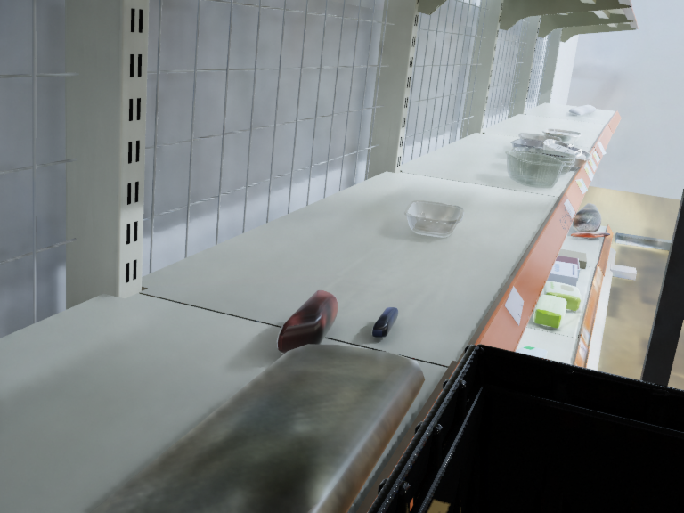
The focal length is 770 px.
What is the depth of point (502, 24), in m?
1.931
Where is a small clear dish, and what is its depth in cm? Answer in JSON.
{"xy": [421, 210], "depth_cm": 98.8}
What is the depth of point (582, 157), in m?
1.575
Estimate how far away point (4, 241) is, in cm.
59.5
